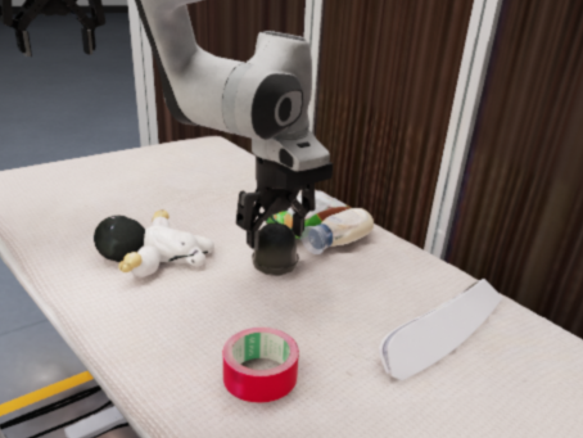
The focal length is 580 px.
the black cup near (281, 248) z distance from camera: 968 mm
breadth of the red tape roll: 95 mm
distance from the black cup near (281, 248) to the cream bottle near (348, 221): 173 mm
